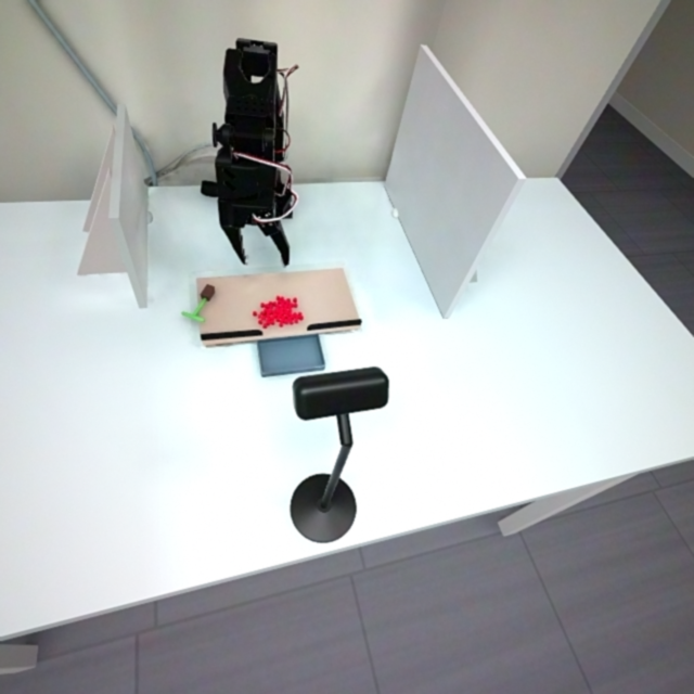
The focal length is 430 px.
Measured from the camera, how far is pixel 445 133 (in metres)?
0.591

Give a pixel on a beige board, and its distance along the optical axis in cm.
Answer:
(228,322), 56.4 cm

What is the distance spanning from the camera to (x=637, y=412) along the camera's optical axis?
1.974 feet

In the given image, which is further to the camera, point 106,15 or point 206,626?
point 206,626

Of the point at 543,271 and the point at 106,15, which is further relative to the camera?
the point at 543,271

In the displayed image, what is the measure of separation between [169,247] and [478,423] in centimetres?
51.5

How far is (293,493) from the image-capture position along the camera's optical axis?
461mm

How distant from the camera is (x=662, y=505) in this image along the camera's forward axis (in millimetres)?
1328

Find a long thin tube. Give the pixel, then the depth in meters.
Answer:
(100, 91), 0.609 meters

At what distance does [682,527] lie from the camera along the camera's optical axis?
4.254 ft

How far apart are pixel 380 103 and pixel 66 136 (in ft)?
1.647

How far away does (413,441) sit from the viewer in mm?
524

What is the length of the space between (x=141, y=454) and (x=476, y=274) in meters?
0.542

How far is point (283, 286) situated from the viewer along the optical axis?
0.615 meters

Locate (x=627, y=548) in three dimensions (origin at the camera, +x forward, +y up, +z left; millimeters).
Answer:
(1234, -581, -809)

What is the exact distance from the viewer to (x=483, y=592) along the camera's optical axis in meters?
1.109

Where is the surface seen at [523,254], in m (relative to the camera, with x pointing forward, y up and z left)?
(0.770, 0.167, -0.317)

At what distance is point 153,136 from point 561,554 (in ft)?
4.559

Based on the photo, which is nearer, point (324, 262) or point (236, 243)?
point (236, 243)
